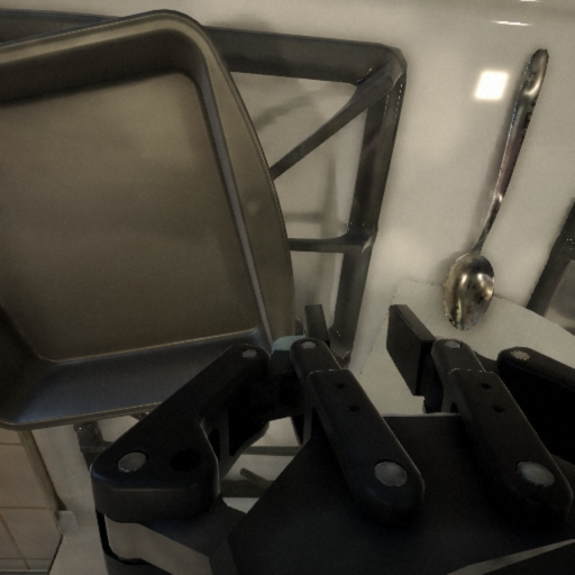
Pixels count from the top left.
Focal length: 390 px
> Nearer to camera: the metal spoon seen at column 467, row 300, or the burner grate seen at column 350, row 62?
The burner grate
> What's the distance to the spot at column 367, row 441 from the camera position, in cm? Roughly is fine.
7 centimetres
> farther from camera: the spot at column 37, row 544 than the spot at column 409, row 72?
Yes
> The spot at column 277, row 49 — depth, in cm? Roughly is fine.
22 centimetres
